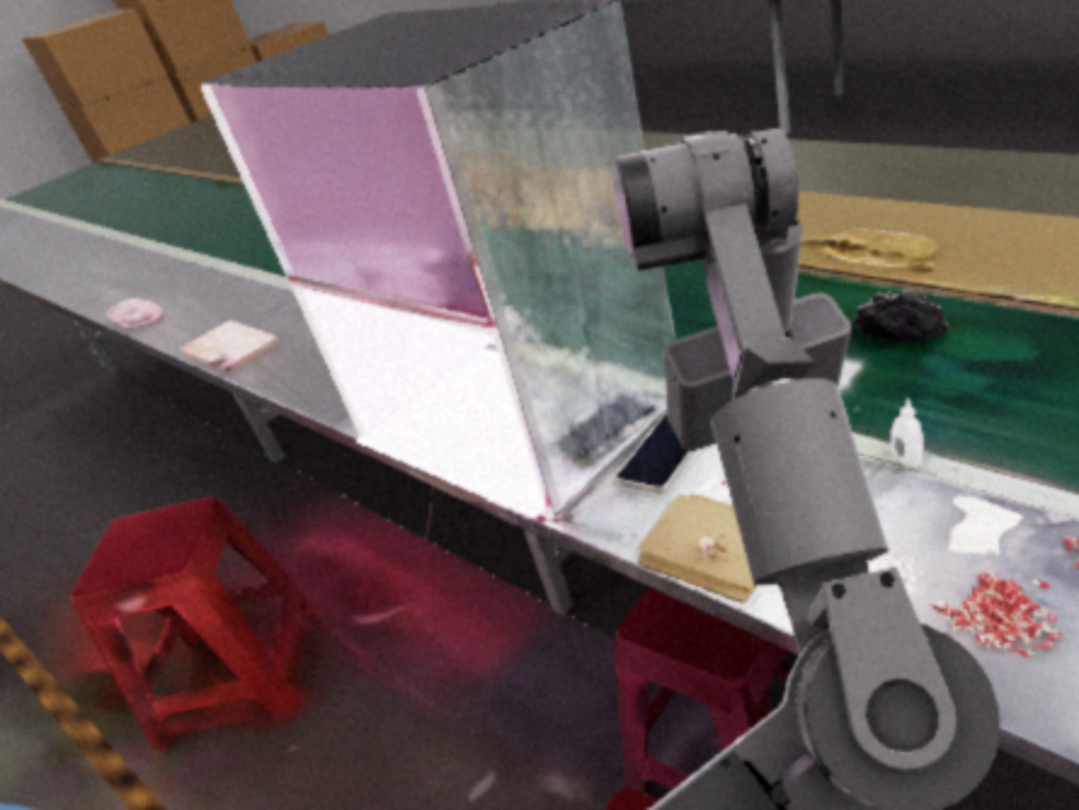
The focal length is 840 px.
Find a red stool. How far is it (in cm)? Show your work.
Location: (115, 575)
Opposite edges: (144, 512), (248, 698)
Apparent span = √((248 - 144)² + (698 - 512)²) = 213 px
Real span ≈ 48.8 cm
Distance from the camera = focal length · real span / apparent span = 840 · 48.8 / 213 = 192.5 cm
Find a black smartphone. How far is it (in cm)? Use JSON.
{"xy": [648, 476], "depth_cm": 115.7}
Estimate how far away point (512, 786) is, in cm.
172.4
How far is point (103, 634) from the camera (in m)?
1.805
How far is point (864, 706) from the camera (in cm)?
29.6
